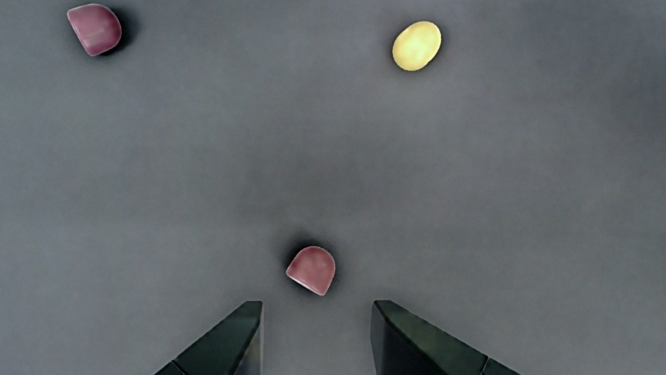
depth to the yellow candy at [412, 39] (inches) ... 5.3
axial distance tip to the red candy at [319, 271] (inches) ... 0.9
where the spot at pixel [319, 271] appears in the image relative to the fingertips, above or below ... above
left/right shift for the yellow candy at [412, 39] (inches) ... right 1.2
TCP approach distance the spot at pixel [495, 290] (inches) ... 1.3
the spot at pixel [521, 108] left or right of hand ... right
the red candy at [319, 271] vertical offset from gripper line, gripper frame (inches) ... up 0.1
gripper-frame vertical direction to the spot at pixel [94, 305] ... down
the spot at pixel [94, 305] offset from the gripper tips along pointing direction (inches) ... 1.2
